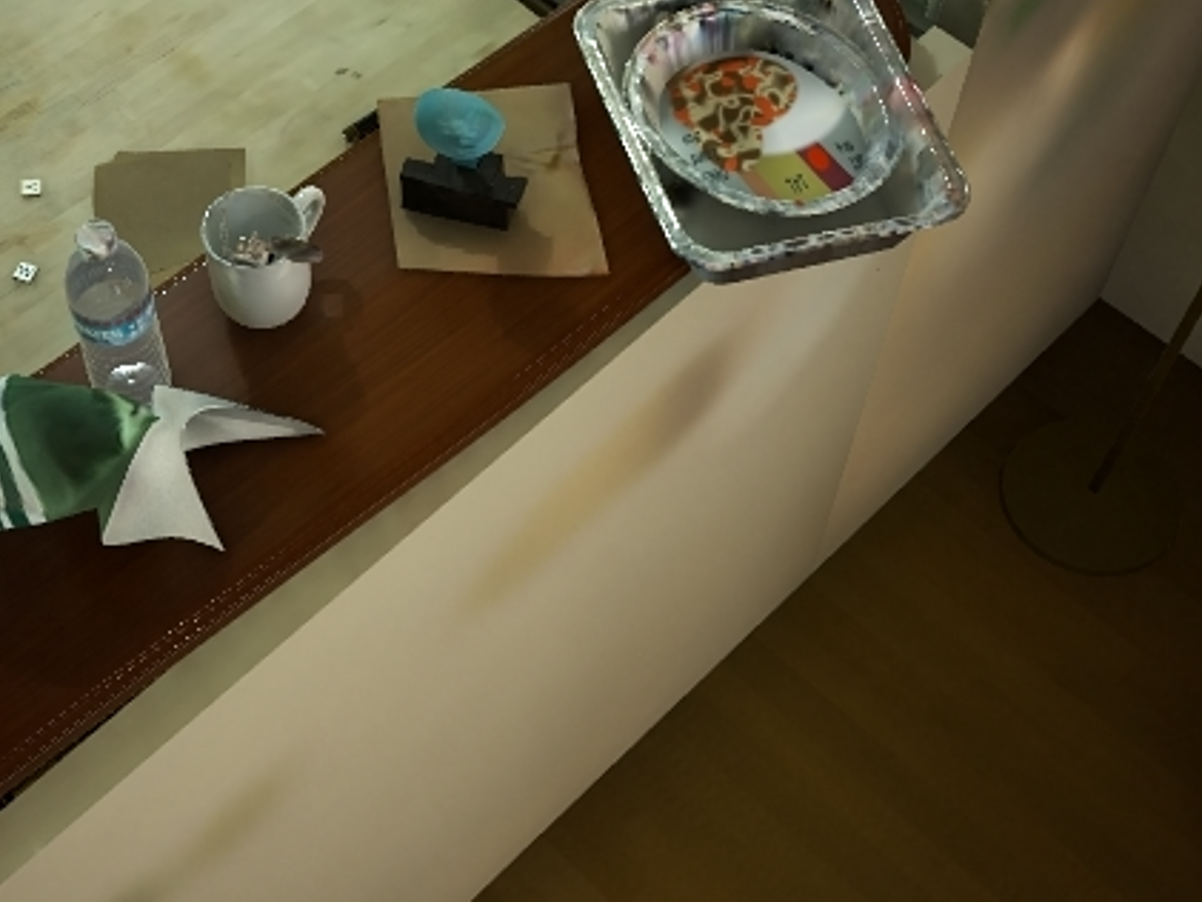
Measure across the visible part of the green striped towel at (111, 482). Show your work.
True size ≈ 11.7 cm
Edges: (110, 545), (113, 391)
Apparent size = √((113 - 110)² + (545 - 391)²) = 154 px
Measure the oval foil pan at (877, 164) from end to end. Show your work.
True size ≈ 24.3 cm
Edges: (640, 45), (892, 171)
Apparent size = √((892 - 640)² + (171 - 45)²) = 282 px
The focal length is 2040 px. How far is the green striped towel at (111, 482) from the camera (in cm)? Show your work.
Depth = focal length · true size / apparent size = 2040 · 11.7 / 154 = 155.0 cm
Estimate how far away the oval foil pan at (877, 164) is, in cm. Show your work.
Depth = focal length · true size / apparent size = 2040 · 24.3 / 282 = 175.8 cm
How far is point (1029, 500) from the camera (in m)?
2.78
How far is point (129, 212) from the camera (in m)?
1.95
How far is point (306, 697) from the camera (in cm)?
169.0
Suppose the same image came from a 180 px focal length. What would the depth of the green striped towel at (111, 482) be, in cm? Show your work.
Depth = focal length · true size / apparent size = 180 · 11.7 / 154 = 13.7 cm
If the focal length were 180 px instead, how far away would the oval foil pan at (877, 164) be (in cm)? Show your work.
Depth = focal length · true size / apparent size = 180 · 24.3 / 282 = 15.5 cm
